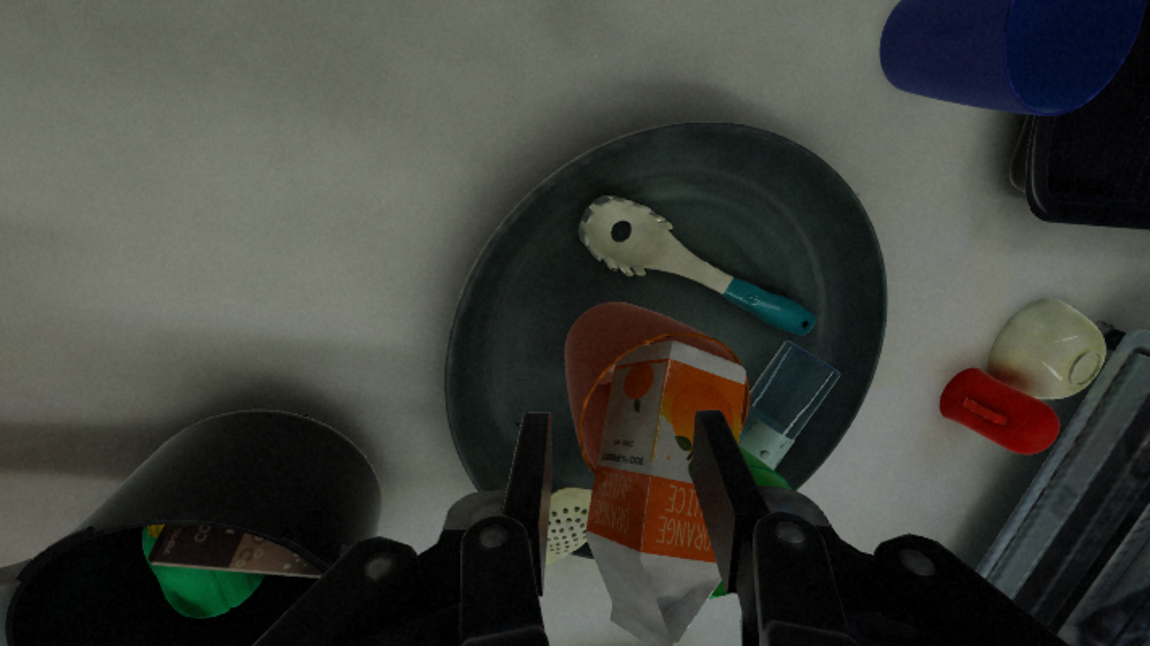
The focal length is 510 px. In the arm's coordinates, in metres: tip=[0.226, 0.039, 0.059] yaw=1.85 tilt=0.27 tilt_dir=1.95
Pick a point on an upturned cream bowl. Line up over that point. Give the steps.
Upturned cream bowl: at (1057, 362)
Where the gripper would land: (529, 282)
Offset right in the picture ≈ 0.366 m
Offset up in the picture ≈ -0.083 m
Picture right, in the arm's axes = (cos(yaw), sin(yaw)) = (cos(1.85), sin(1.85)) = (-0.276, 0.961)
Picture up, in the arm's axes = (-sin(yaw), cos(yaw)) = (-0.961, -0.276)
Move = offset right * picture right + offset up * picture up = 0.366 * (-0.276, 0.961) + (-0.083) * (-0.961, -0.276) = (-0.021, 0.375) m
Goal = tip + move = (0.226, 0.039) + (-0.021, 0.375) = (0.205, 0.414) m
Distance to move = sqrt((-0.021)^2 + 0.375^2) = 0.376 m
Already lined up (within 0.02 m)? 0.376 >= 0.02, so no
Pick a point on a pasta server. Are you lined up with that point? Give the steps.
Pasta server: at (651, 228)
Where the gripper would land: (529, 282)
Offset right in the picture ≈ 0.066 m
Offset up in the picture ≈ 0.026 m
Picture right, in the arm's axes = (cos(yaw), sin(yaw)) = (cos(1.85), sin(1.85)) = (-0.276, 0.961)
Picture up, in the arm's axes = (-sin(yaw), cos(yaw)) = (-0.961, -0.276)
Move = offset right * picture right + offset up * picture up = 0.066 * (-0.276, 0.961) + 0.026 * (-0.961, -0.276) = (-0.043, 0.056) m
Goal = tip + move = (0.226, 0.039) + (-0.043, 0.056) = (0.183, 0.095) m
Distance to move = sqrt((-0.043)^2 + 0.056^2) = 0.071 m
Lined up (within 0.02 m)? 0.071 >= 0.02, so no
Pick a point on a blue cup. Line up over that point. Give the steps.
Blue cup: at (997, 10)
Where the gripper would land: (529, 282)
Offset right in the picture ≈ 0.187 m
Offset up in the picture ≈ 0.121 m
Picture right, in the arm's axes = (cos(yaw), sin(yaw)) = (cos(1.85), sin(1.85)) = (-0.276, 0.961)
Picture up, in the arm's axes = (-sin(yaw), cos(yaw)) = (-0.961, -0.276)
Move = offset right * picture right + offset up * picture up = 0.187 * (-0.276, 0.961) + 0.121 * (-0.961, -0.276) = (-0.168, 0.146) m
Goal = tip + move = (0.226, 0.039) + (-0.168, 0.146) = (0.058, 0.185) m
Distance to move = sqrt((-0.168)^2 + 0.146^2) = 0.223 m
Already lined up (within 0.02 m)? 0.223 >= 0.02, so no
